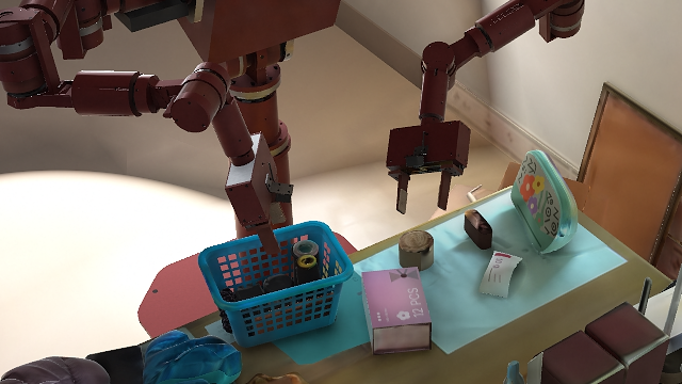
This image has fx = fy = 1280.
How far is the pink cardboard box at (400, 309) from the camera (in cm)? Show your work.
Real span ≈ 10.8 cm
Edges: (365, 313), (428, 307)
Span in pixels = √((428 - 365)² + (313 - 307)²) = 63 px
Depth = focal length × real span / span in pixels = 1280 × 10.8 / 63 = 219.4 cm
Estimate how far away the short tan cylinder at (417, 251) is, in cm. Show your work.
Real span ≈ 6.4 cm
Edges: (398, 251), (433, 251)
Span in pixels = 433 - 398 = 35 px
Depth = focal length × real span / span in pixels = 1280 × 6.4 / 35 = 234.1 cm
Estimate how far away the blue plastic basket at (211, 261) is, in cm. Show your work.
Real span ≈ 24.1 cm
Edges: (214, 301), (351, 263)
Span in pixels = √((351 - 214)² + (301 - 263)²) = 142 px
Depth = focal length × real span / span in pixels = 1280 × 24.1 / 142 = 217.2 cm
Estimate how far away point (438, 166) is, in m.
2.244
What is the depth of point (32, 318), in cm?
338.7
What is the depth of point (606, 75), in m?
3.381
